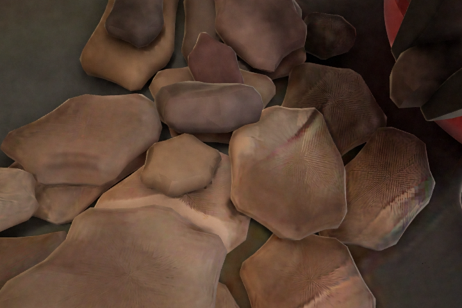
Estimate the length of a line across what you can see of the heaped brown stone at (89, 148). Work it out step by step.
Actual size: about 2.5 cm
Opposite edges: (64, 102), (109, 182)
Size in pixels = sqrt((109 - 64)^2 + (182 - 102)^2) = 92 px
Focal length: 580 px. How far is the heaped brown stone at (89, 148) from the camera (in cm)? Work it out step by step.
Distance = focal length * actual size / size in pixels = 580 * 2.5 / 92 = 15.8 cm
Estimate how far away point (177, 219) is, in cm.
14.2
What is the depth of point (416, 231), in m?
0.19
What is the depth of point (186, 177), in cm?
15.2
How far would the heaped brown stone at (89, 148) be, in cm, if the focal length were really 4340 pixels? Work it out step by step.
Distance = focal length * actual size / size in pixels = 4340 * 2.5 / 92 = 117.9 cm
